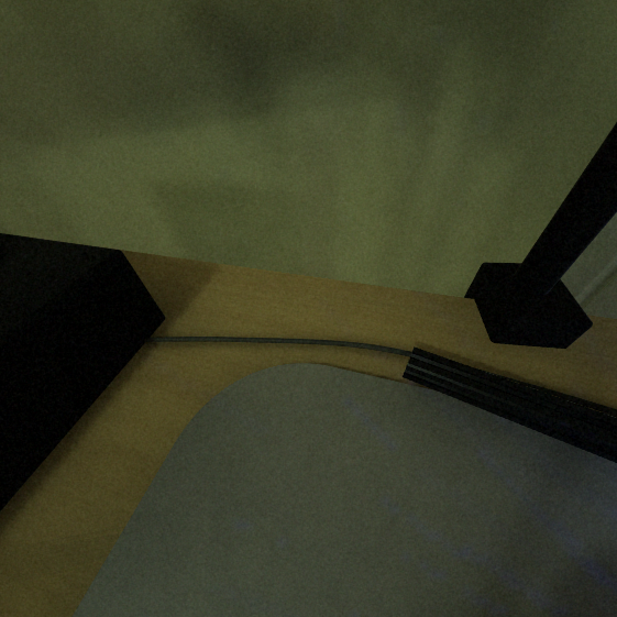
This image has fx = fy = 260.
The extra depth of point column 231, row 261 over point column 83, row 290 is 34.8 in.
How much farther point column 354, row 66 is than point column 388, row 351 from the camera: 17.6 in.
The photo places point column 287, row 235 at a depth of 39.4 in.
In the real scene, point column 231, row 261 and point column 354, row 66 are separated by 27.7 in, point to point.
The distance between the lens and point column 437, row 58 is 26.8 in.
